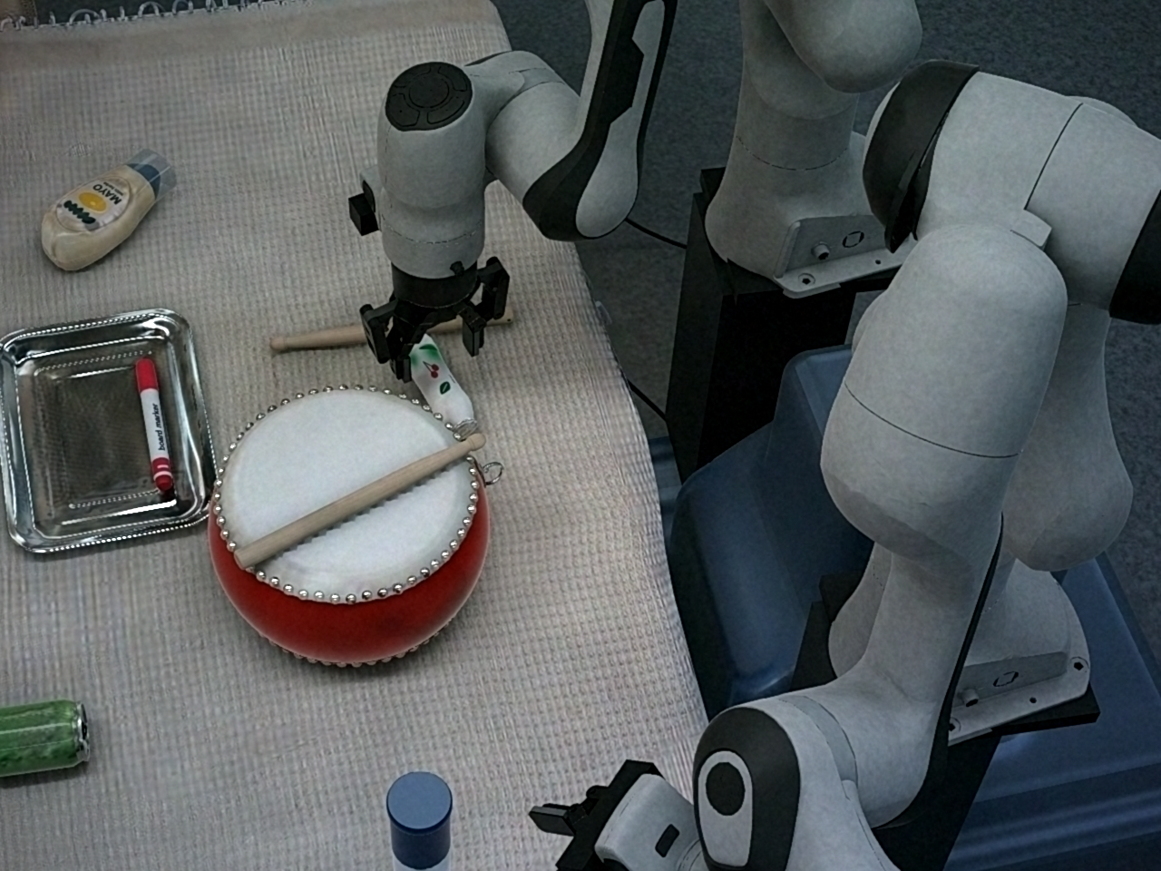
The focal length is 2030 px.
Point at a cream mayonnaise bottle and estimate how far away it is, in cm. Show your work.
Pixel: (80, 245)
Edge pixels: (44, 252), (148, 182)
Size in the image = √((148 − 44)² + (252 − 182)²) = 125 px
True size ≈ 12.3 cm
Depth = focal length × true size / size in the image = 2030 × 12.3 / 125 = 199.8 cm
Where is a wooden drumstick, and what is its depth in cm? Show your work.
Pixel: (424, 470)
Edge pixels: (236, 562), (485, 437)
Size in the image = √((485 − 236)² + (562 − 437)²) = 279 px
True size ≈ 23.5 cm
Depth = focal length × true size / size in the image = 2030 × 23.5 / 279 = 171.0 cm
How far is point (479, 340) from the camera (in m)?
1.87
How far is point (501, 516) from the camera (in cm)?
183.9
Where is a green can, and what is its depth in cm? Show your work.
Pixel: (22, 749)
Edge pixels: (37, 702), (46, 770)
Size in the image = √((46 − 37)² + (770 − 702)²) = 69 px
True size ≈ 5.5 cm
Depth = focal length × true size / size in the image = 2030 × 5.5 / 69 = 161.8 cm
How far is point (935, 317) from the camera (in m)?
1.11
